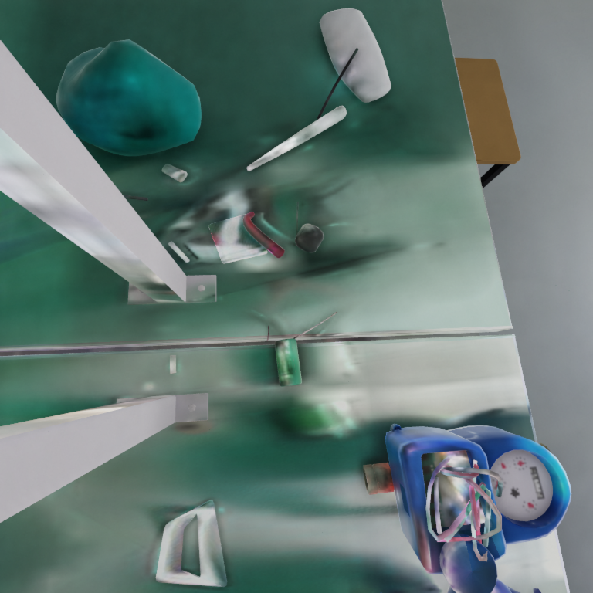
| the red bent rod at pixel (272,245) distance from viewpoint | 16.4 inches |
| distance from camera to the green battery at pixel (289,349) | 14.7 inches |
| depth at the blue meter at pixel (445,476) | 11.1 inches |
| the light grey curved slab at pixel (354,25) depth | 19.4 inches |
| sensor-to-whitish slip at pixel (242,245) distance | 16.7 inches |
